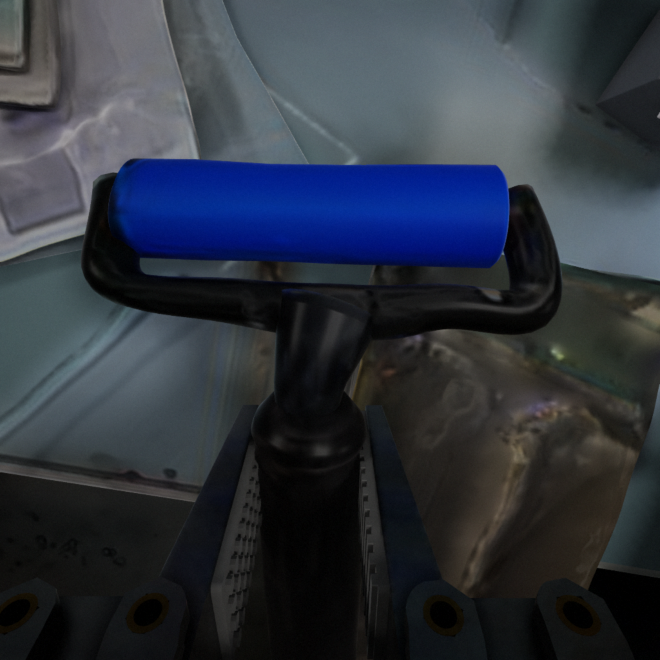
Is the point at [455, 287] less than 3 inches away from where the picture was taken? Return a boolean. False
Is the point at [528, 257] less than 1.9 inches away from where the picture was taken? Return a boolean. False
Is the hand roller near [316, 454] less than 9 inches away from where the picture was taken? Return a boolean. True
